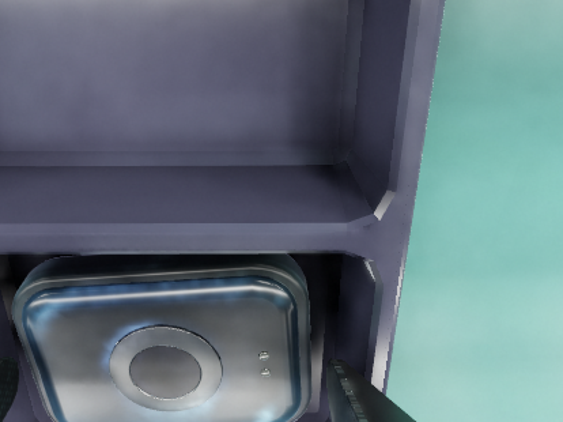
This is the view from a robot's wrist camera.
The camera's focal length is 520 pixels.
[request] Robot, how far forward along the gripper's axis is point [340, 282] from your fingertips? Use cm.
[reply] 0.7 cm
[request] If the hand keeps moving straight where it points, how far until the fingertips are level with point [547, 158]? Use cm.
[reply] 3.0 cm
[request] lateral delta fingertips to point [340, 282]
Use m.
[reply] right by 0.030 m
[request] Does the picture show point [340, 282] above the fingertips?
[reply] yes
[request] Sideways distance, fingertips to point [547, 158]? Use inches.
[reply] right by 3.1 in
